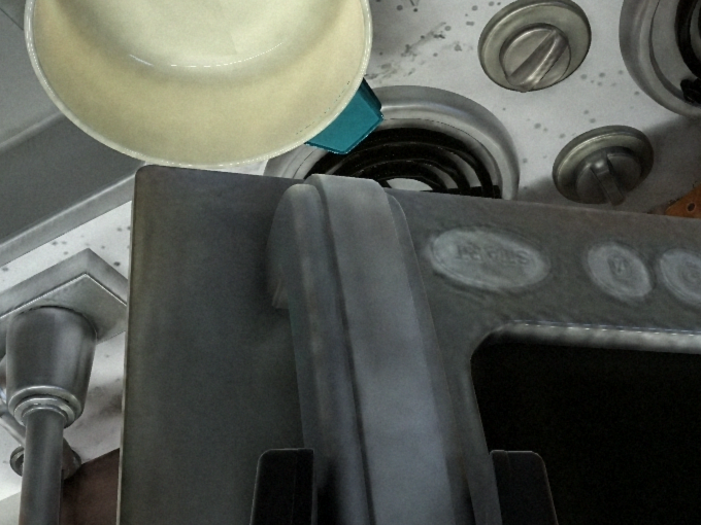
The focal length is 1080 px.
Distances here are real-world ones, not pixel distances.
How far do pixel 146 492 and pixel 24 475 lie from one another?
1.303 ft

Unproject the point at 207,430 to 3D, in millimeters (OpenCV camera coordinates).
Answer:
(-22, 26, 170)

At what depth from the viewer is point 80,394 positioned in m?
0.563

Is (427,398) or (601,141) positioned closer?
(427,398)

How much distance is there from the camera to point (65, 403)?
21.81 inches

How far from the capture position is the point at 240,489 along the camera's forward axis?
0.164 m

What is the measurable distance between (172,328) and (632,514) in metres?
0.086

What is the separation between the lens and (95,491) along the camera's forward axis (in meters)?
0.709

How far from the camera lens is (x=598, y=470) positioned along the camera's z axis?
7.52 inches

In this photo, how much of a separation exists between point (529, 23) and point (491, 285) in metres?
0.309

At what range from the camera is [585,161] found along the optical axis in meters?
0.555

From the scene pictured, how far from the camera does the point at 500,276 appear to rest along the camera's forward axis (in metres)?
0.209

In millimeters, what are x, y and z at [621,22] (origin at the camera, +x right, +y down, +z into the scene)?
(126, -112, 498)

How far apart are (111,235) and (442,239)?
0.386 m

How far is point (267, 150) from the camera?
43.5cm

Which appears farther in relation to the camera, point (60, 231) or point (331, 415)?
point (60, 231)

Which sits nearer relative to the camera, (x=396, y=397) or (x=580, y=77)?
(x=396, y=397)
